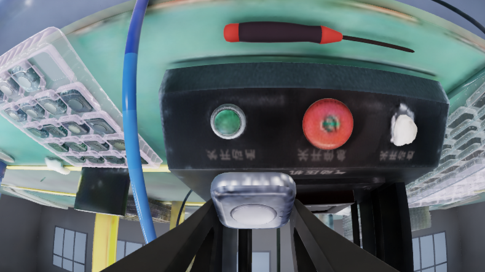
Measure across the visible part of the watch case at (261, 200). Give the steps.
Physical span: about 3.7 cm
Opposite edges: (212, 200), (294, 200)
Span in the image = 294 - 212 = 82 px
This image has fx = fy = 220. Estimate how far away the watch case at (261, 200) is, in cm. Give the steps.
Depth = focal length * physical span / span in the image = 220 * 3.7 / 82 = 9.9 cm
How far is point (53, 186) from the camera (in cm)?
71.7
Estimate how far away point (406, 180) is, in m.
0.232
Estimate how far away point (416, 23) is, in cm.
12.5
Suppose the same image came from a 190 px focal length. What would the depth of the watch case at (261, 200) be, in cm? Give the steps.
Depth = focal length * physical span / span in the image = 190 * 3.7 / 82 = 8.6 cm
